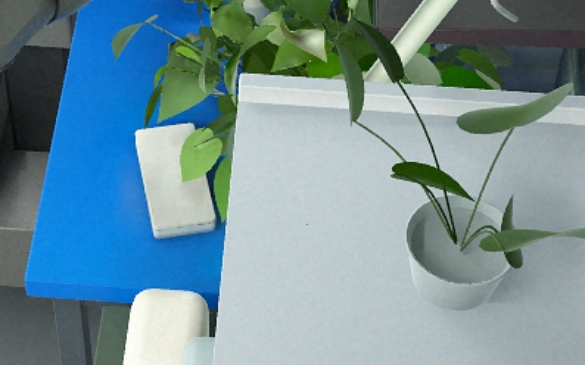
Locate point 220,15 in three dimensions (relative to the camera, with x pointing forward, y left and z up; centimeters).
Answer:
(198.3, 9.6, 22.2)

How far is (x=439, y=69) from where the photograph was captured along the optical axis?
1.980 meters

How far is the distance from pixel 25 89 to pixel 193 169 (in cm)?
83.1

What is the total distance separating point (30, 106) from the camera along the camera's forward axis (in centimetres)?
274.2

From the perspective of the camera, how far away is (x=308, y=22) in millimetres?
1967

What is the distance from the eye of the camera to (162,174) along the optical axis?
2112mm

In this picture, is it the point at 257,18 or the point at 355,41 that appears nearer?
the point at 355,41

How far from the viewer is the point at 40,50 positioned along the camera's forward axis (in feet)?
8.608

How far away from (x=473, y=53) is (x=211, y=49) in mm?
354

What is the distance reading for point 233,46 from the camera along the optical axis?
2.052 metres

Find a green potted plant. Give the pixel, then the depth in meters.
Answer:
(180, 89), 2.020 meters

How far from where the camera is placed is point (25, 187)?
278.4cm

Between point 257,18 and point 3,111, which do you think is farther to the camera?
point 3,111

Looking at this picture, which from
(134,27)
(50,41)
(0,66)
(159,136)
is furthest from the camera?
(50,41)

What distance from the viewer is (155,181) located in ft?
6.899

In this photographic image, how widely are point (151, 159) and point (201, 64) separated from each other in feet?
0.616

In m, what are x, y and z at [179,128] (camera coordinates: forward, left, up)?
(2.166, 0.164, 0.078)

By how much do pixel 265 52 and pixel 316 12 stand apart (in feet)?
0.286
